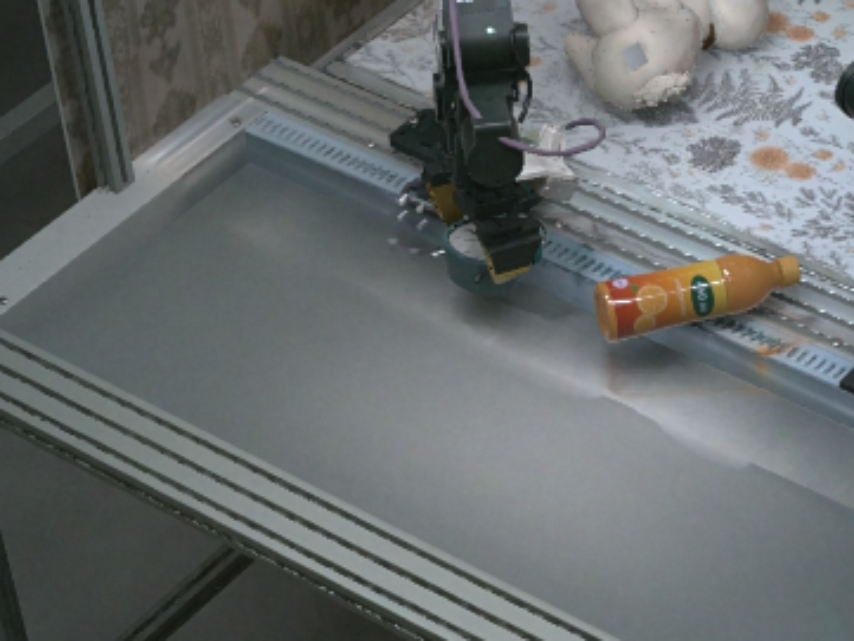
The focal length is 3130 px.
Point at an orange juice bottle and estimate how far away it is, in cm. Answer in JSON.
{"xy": [743, 292], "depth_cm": 312.3}
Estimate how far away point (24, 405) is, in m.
3.13
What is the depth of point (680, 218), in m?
3.31
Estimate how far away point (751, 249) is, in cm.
327.2
